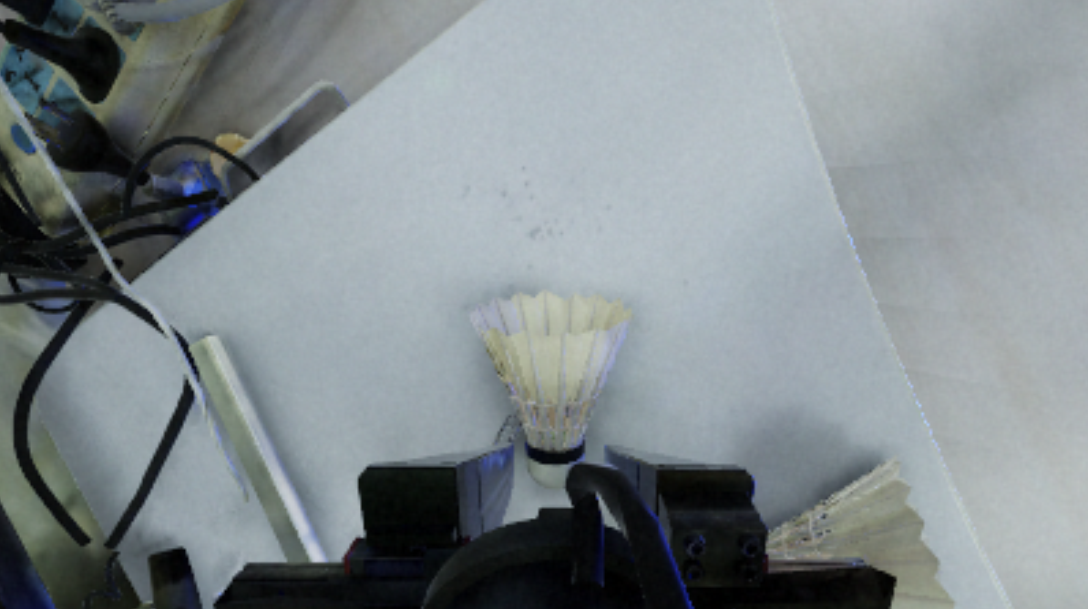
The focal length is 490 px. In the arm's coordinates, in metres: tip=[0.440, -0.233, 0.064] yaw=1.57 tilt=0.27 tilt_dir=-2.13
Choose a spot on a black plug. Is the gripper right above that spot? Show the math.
Black plug: at (80, 55)
Going straight down, the gripper lands at: (568, 440)
Offset right in the image: about -0.283 m
Offset up in the image: about 0.201 m
Image right, in the arm's axes = (cos(yaw), sin(yaw)) = (cos(1.57), sin(1.57)) = (0.001, 1.000)
Image up, in the arm's axes = (-sin(yaw), cos(yaw)) = (-1.000, 0.001)
Move = offset right * image right + offset up * image up = -0.283 * (0.001, 1.000) + 0.201 * (-1.000, 0.001) = (-0.201, -0.283) m
Goal = tip + move = (0.440, -0.233) + (-0.201, -0.283) = (0.239, -0.516) m
Length of the move = sqrt((-0.201)^2 + (-0.283)^2) = 0.347 m
Lined up (within 0.02 m)? 0.347 >= 0.02, so no
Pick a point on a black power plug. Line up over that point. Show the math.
Black power plug: at (91, 137)
Going straight down, the gripper lands at: (568, 440)
Offset right in the image: about -0.274 m
Offset up in the image: about 0.156 m
Image right, in the arm's axes = (cos(yaw), sin(yaw)) = (cos(1.57), sin(1.57)) = (0.001, 1.000)
Image up, in the arm's axes = (-sin(yaw), cos(yaw)) = (-1.000, 0.001)
Move = offset right * image right + offset up * image up = -0.274 * (0.001, 1.000) + 0.156 * (-1.000, 0.001) = (-0.156, -0.274) m
Goal = tip + move = (0.440, -0.233) + (-0.156, -0.274) = (0.284, -0.507) m
Length of the move = sqrt((-0.156)^2 + (-0.274)^2) = 0.315 m
Lined up already (within 0.02 m)? 0.315 >= 0.02, so no
